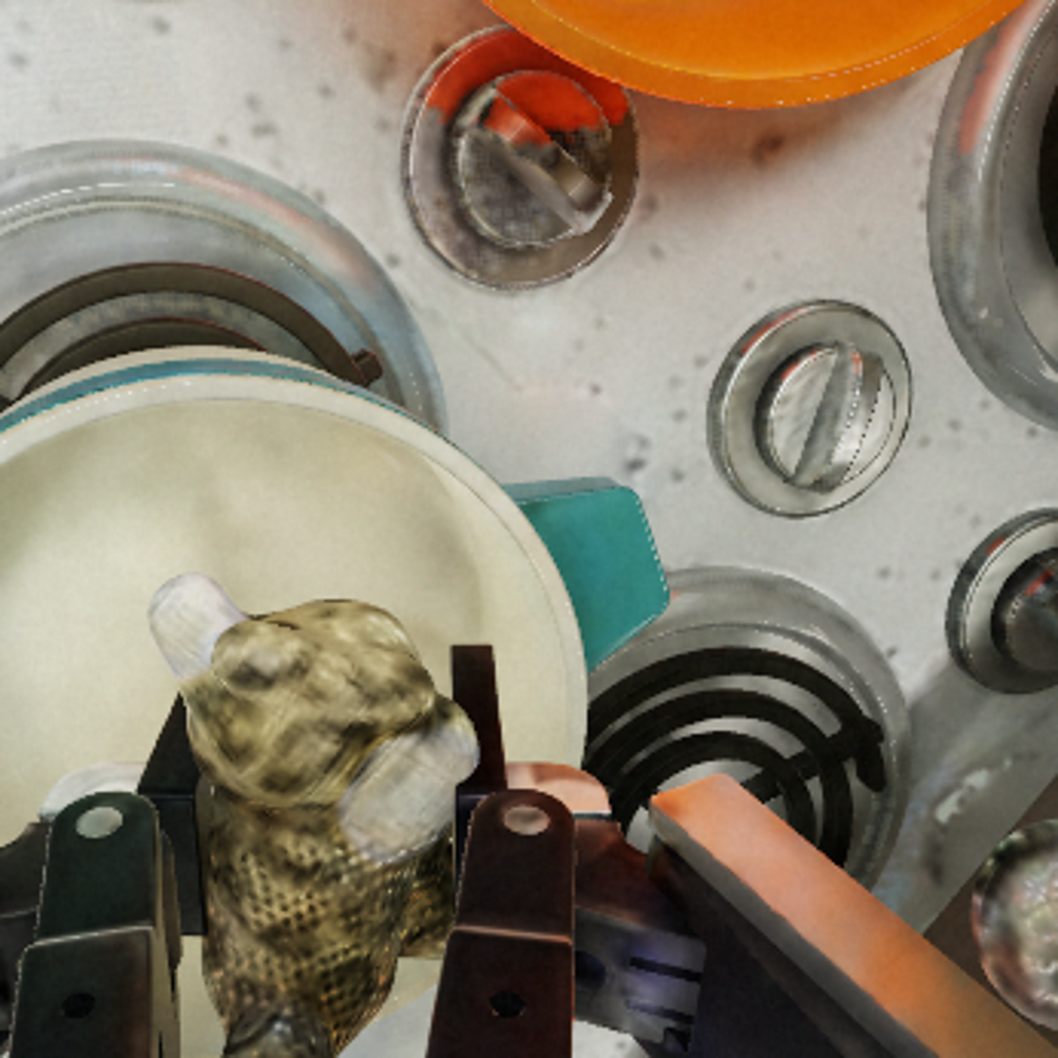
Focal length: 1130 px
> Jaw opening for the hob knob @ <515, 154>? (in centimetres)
3.5cm.
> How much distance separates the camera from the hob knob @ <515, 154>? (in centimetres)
22.3cm.
